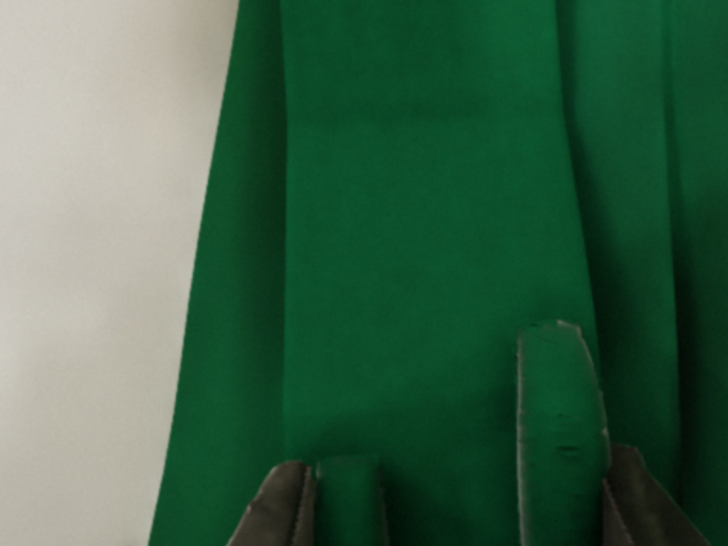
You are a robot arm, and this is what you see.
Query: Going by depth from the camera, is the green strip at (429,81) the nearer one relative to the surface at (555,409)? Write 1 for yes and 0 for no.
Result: 0
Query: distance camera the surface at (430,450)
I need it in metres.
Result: Around 0.105 m.
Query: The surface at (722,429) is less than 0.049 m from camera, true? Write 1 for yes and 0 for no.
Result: 0
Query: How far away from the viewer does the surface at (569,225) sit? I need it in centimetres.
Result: Around 11.3 cm.
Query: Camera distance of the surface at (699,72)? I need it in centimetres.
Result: Around 12.0 cm.
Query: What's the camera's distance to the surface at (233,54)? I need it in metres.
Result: Around 0.136 m.
